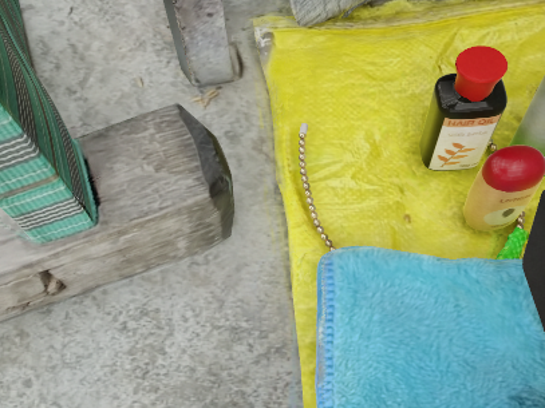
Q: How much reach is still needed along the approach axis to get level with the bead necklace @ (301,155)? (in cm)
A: 34.4 cm
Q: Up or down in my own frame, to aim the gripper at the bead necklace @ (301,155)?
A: Down
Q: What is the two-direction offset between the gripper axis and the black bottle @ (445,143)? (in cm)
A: Right: 16.4 cm, then down: 14.4 cm
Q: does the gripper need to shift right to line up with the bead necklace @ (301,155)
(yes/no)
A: Yes
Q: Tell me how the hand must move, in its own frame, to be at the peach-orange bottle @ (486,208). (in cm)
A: Right: 18.2 cm, then down: 16.9 cm, then forward: 28.3 cm
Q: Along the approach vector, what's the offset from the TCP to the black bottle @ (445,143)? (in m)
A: 0.325 m
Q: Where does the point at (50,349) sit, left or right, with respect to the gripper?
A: Left
